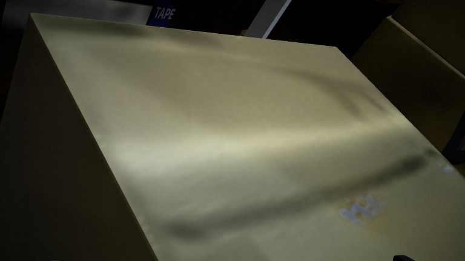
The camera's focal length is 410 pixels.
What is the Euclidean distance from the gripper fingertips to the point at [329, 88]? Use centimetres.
About 19.4 centimetres

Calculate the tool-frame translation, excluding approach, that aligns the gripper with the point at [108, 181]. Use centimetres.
4.1 centimetres to the left, then 1.1 centimetres up

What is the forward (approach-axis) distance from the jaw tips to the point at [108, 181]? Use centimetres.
About 3.3 centimetres

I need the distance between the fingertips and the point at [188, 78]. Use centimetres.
About 11.1 centimetres

